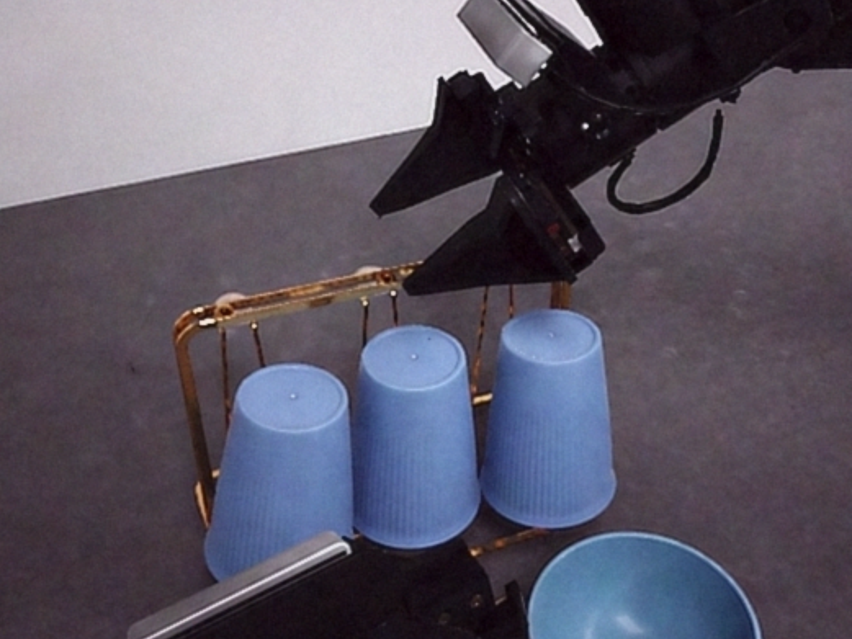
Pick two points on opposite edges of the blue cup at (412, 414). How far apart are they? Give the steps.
True size ≈ 12.7 cm
Edge pixels: (409, 325), (418, 547)
Size in pixels = √((418 - 409)² + (547 - 325)²) = 222 px
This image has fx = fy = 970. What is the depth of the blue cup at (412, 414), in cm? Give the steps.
Distance from the camera = focal length · true size / size in pixels = 970 · 12.7 / 222 = 55.5 cm
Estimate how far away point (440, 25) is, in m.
1.039
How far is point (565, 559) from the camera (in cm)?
53.7
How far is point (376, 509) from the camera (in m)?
0.550
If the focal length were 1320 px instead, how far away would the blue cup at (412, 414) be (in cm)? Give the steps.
Distance from the camera = focal length · true size / size in pixels = 1320 · 12.7 / 222 = 75.5 cm
